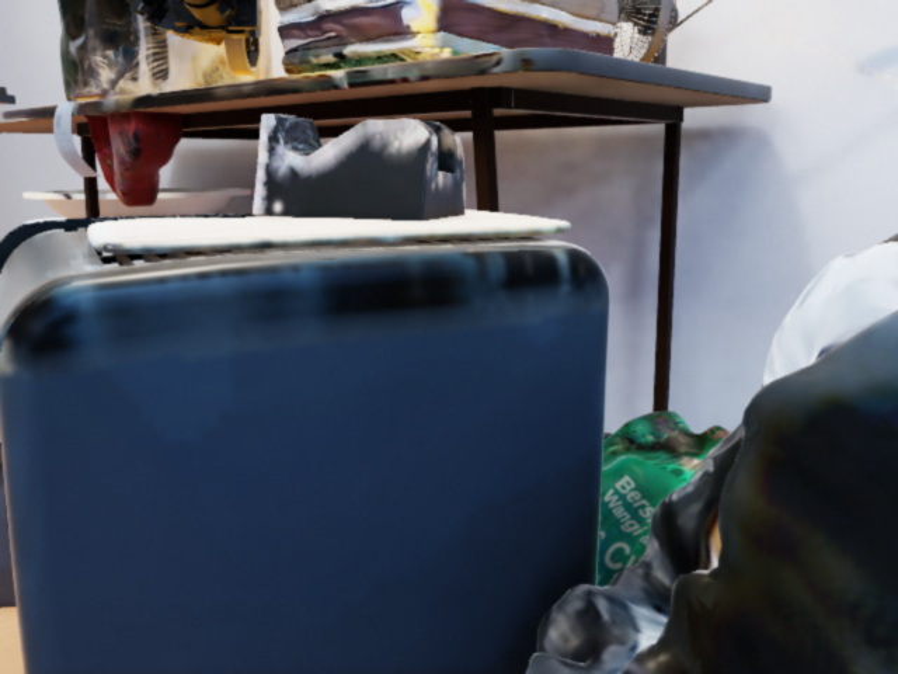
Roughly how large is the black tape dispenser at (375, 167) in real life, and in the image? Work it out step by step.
True size ≈ 16.4 cm
Endpoints: (258, 164), (464, 171)
Apparent size = sqrt((464 - 258)^2 + (171 - 164)^2) = 206 px
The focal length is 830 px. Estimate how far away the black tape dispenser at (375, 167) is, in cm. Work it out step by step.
Distance from the camera = focal length * true size / apparent size = 830 * 16.4 / 206 = 66.1 cm
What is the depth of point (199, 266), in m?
0.45
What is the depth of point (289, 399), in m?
0.47
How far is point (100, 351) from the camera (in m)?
0.42
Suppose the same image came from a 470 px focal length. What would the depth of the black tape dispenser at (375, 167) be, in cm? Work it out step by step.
Distance from the camera = focal length * true size / apparent size = 470 * 16.4 / 206 = 37.4 cm
